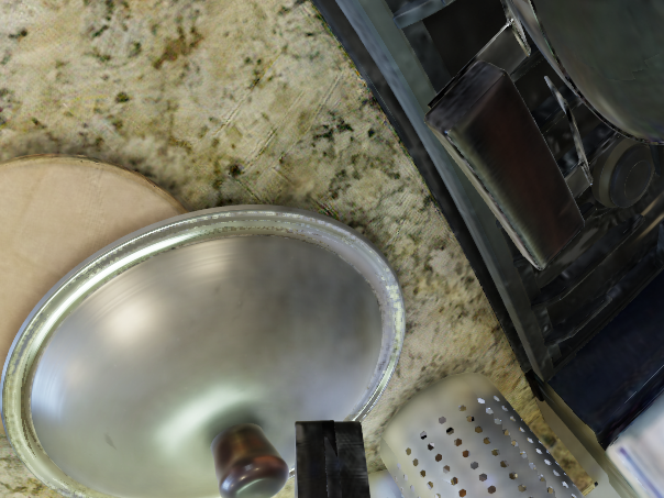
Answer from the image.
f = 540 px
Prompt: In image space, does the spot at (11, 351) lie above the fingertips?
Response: yes

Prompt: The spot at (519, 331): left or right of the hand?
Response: right

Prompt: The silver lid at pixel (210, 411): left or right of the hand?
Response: left

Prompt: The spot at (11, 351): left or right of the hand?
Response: left

